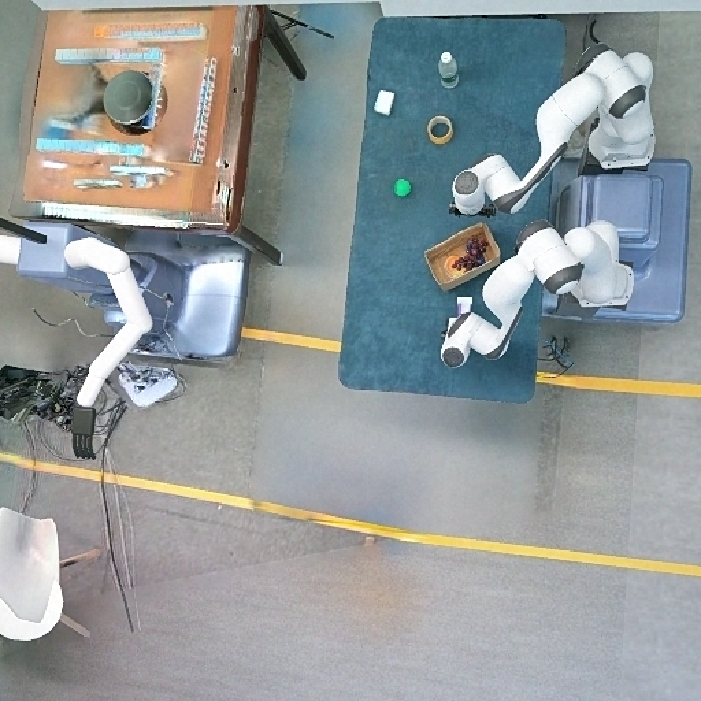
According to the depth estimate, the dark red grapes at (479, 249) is 2.68 m from the camera.
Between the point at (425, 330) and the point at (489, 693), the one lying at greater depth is the point at (489, 693).
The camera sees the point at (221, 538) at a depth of 3.64 m.
